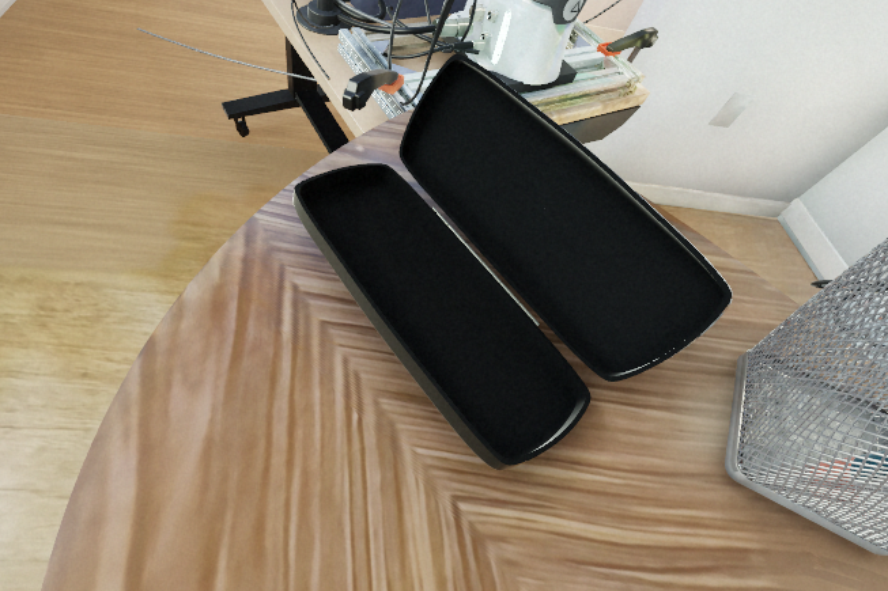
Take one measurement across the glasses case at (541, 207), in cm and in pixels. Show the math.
Real size ≈ 16.3 cm
Edge pixels: (425, 91), (683, 349)
Apparent size = √((683 - 425)² + (349 - 91)²) = 365 px
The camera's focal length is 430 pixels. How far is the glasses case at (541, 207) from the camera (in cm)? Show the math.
Distance from the camera = focal length × real size / apparent size = 430 × 16.3 / 365 = 19.2 cm
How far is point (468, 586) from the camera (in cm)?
15.1
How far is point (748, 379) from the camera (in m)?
0.196
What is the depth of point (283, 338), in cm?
18.8
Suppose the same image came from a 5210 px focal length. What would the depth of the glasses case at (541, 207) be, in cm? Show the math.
Distance from the camera = focal length × real size / apparent size = 5210 × 16.3 / 365 = 232.7 cm
